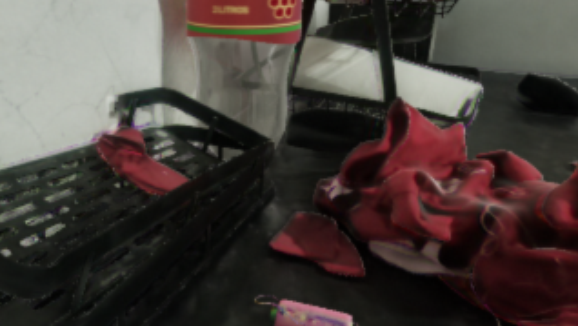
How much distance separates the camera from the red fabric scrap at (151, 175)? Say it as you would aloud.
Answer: Thirty-eight centimetres
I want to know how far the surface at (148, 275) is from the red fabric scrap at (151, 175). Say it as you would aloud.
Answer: Thirteen centimetres
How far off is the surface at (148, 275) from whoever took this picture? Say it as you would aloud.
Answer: Twenty-seven centimetres
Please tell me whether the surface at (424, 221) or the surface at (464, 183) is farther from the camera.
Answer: The surface at (464, 183)
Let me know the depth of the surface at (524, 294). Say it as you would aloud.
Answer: Thirty-two centimetres
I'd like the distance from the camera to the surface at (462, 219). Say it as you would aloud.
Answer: Thirty-five centimetres
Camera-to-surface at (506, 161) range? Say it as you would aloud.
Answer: Forty-four centimetres
